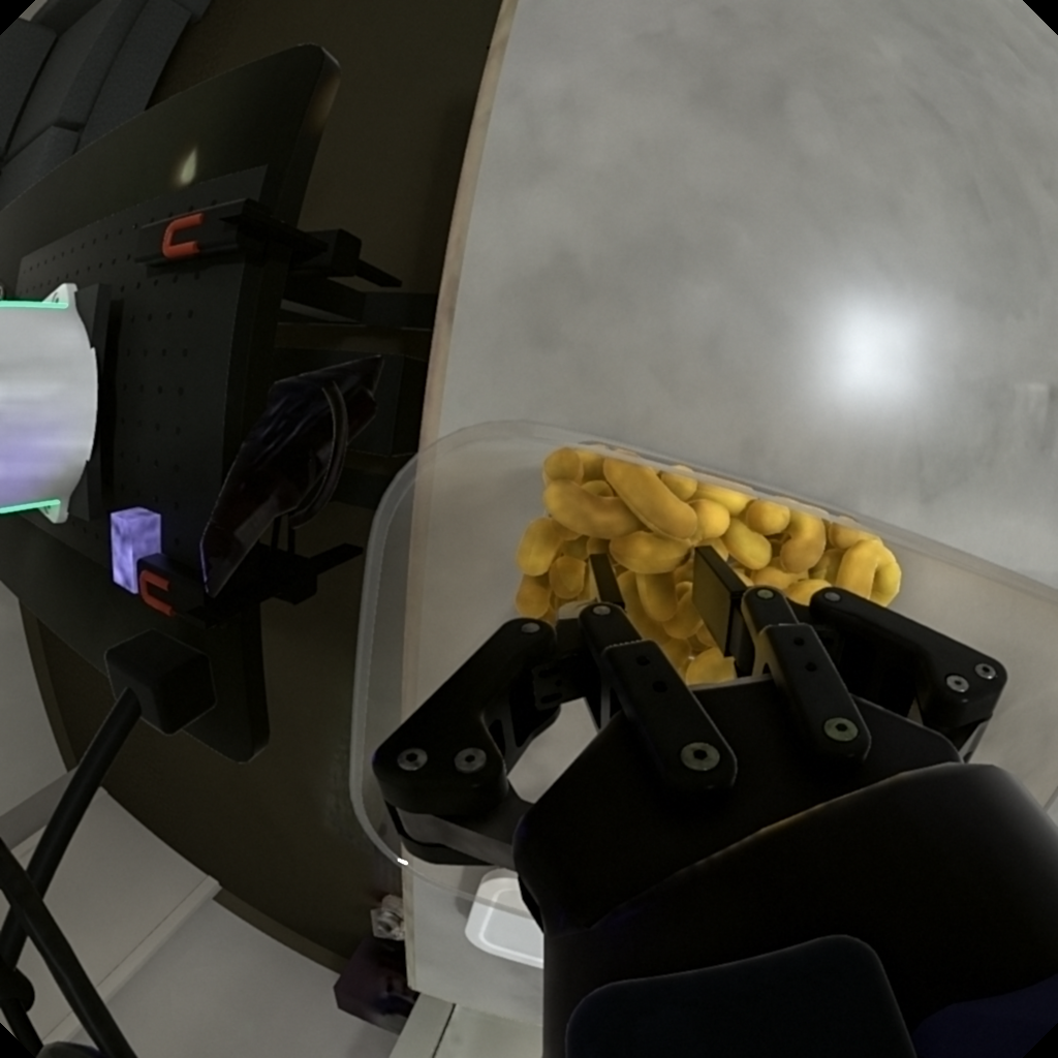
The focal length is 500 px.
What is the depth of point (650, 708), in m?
0.080
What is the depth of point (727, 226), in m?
0.179
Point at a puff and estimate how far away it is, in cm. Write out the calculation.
Pixel: (664, 557)
Endpoints: (610, 552), (691, 552)
Size in pixels = 691 - 610 = 81 px
True size ≈ 2.8 cm
Depth = focal length · true size / size in pixels = 500 · 2.8 / 81 = 17.3 cm
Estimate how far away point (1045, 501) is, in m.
0.161
